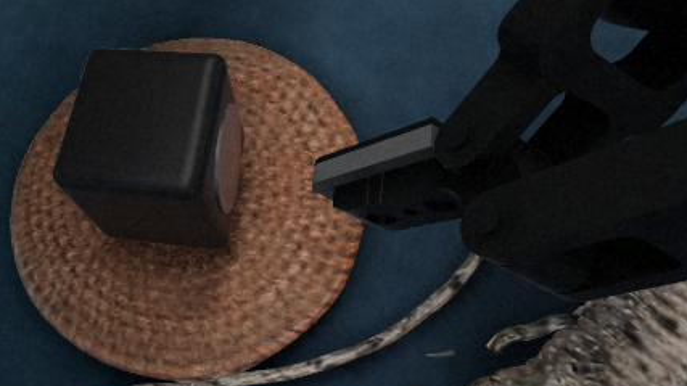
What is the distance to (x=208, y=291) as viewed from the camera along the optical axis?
0.279m

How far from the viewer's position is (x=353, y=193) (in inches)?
6.48

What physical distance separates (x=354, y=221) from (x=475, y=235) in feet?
0.535

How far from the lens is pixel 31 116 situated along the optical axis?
1.048 feet

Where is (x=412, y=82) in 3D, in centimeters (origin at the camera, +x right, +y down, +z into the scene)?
(2.9, -5.0, 32.7)

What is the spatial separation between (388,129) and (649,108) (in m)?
0.177

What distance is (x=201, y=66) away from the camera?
0.790ft

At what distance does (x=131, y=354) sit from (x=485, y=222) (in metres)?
0.182

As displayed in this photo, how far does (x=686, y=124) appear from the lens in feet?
0.367

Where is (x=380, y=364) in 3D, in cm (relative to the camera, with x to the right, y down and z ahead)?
(1.0, 6.1, 27.8)

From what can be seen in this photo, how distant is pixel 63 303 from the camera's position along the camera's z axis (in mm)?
273

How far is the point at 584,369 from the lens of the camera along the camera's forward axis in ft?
0.774

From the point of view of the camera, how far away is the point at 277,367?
10.87 inches
